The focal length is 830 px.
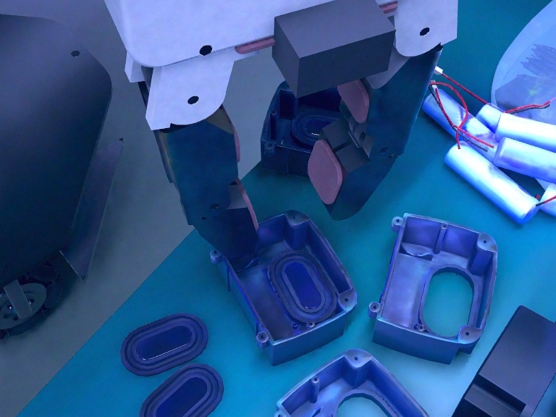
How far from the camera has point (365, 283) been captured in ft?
1.642

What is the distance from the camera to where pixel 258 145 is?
1504mm

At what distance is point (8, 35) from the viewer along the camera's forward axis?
1277mm

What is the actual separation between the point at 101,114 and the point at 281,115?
2.222 ft

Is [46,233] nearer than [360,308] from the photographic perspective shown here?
No

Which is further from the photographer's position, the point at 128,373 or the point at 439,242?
the point at 439,242

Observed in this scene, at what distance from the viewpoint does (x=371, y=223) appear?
1.723ft

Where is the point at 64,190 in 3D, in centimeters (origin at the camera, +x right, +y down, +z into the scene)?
(-28.7, -2.4, 111.3)

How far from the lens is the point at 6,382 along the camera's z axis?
124.0 cm

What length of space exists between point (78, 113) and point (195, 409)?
32.12 inches

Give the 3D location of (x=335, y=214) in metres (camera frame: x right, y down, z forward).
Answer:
(0.032, 0.003, 0.464)

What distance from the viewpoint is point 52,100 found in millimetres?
1203

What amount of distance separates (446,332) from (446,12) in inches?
7.98

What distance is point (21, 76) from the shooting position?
1.229 metres

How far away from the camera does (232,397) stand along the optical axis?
458 mm

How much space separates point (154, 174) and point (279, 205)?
95.9 cm

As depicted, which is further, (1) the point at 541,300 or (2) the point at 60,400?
(1) the point at 541,300
